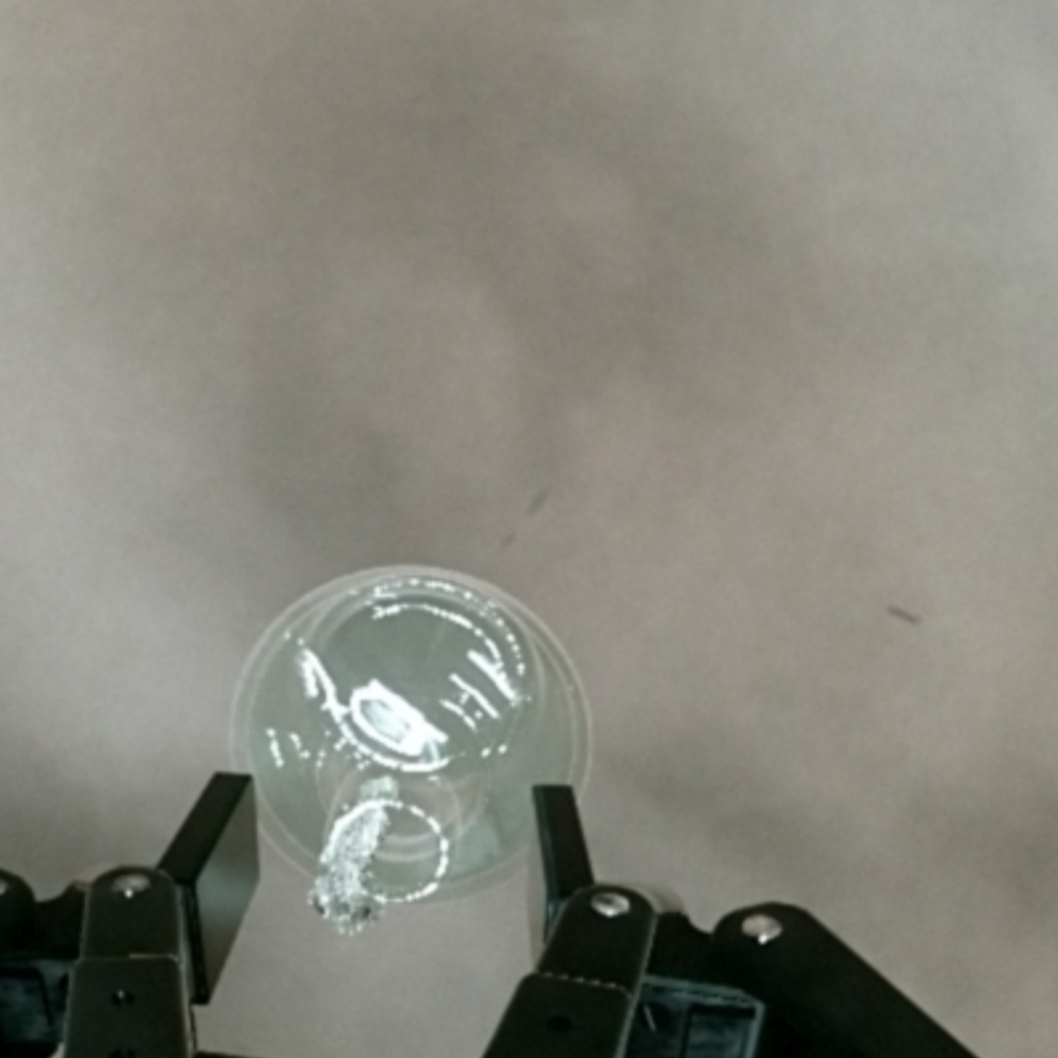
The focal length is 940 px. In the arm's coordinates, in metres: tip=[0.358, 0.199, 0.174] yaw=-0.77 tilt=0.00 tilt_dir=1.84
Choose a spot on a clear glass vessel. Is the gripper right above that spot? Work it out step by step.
Clear glass vessel: at (367, 717)
Where the gripper would land: (418, 683)
Error right in the image ≈ -0.007 m
Error up in the image ≈ 0.013 m (as if seen from straight overhead; perspective puts the point's pixel below the landing spot)
Image right, in the arm's axes = (cos(yaw), sin(yaw)) = (cos(-0.77), sin(-0.77)) = (0.718, -0.696)
Image up, in the arm's axes = (-sin(yaw), cos(yaw)) = (0.696, 0.718)
Move = error right × image right + error up × image up = -0.007 × (0.718, -0.696) + 0.013 × (0.696, 0.718) = (0.004, 0.014) m
Target = tip + move = (0.358, 0.199) + (0.004, 0.014) = (0.362, 0.213) m
Length of the move = √(0.004² + 0.014²) = 0.015 m
Lined up (within 0.02 m)? 0.015 < 0.02, so yes
